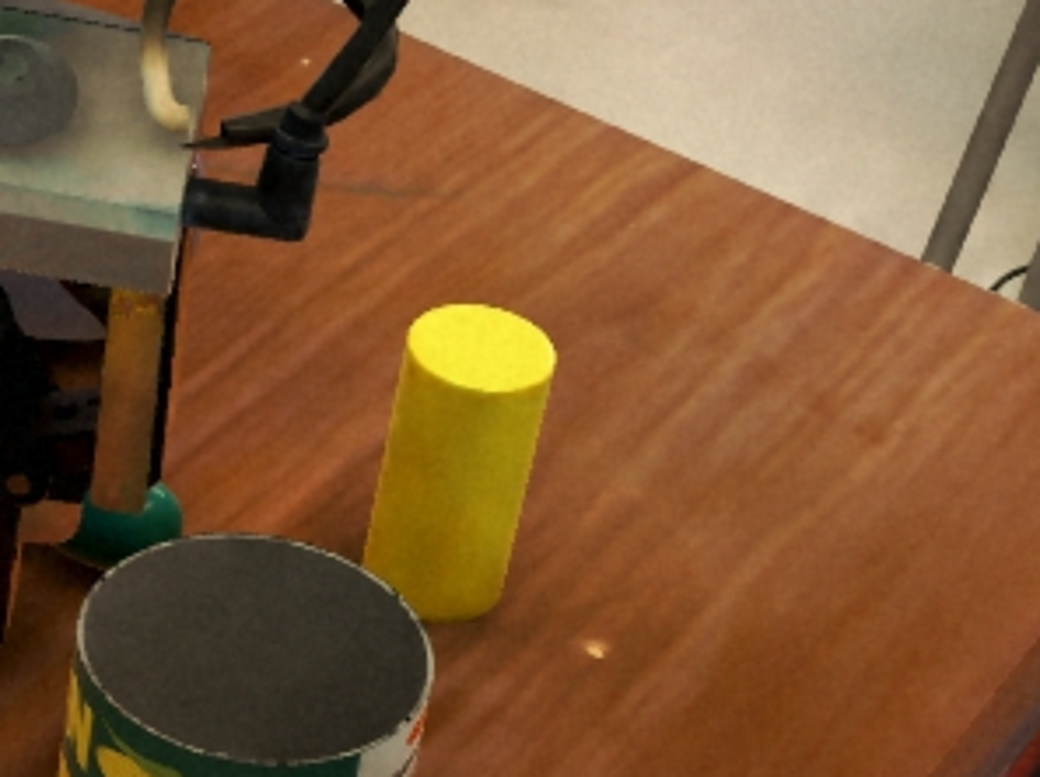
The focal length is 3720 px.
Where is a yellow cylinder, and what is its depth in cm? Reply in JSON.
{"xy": [474, 355], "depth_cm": 73.9}
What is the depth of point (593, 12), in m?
2.550
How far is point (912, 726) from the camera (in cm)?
76.4
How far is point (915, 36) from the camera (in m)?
2.596
